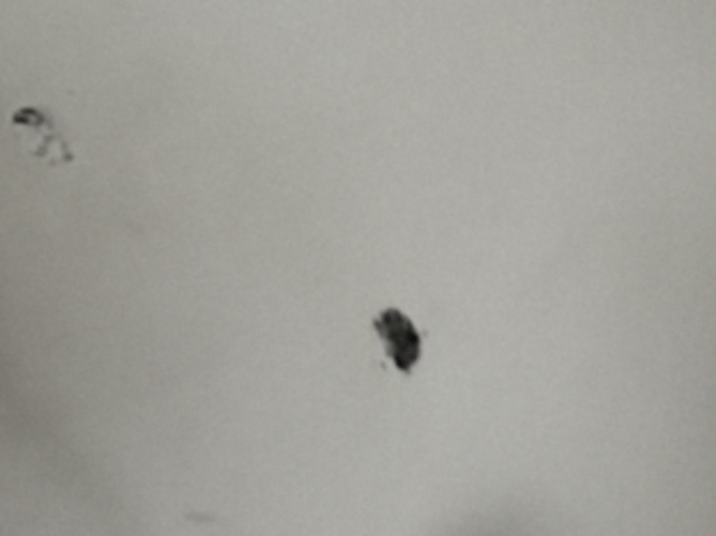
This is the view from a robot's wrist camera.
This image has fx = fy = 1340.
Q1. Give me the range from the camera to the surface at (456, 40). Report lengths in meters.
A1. That's 0.248m.

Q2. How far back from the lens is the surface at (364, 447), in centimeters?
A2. 23.4cm.

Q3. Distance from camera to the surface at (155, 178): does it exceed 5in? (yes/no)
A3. Yes

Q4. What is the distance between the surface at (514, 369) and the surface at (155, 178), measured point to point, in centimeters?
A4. 7.3cm

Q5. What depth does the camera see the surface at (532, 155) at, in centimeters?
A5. Depth: 24.4cm.

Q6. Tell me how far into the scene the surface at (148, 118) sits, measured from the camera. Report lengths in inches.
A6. Its depth is about 9.7in.

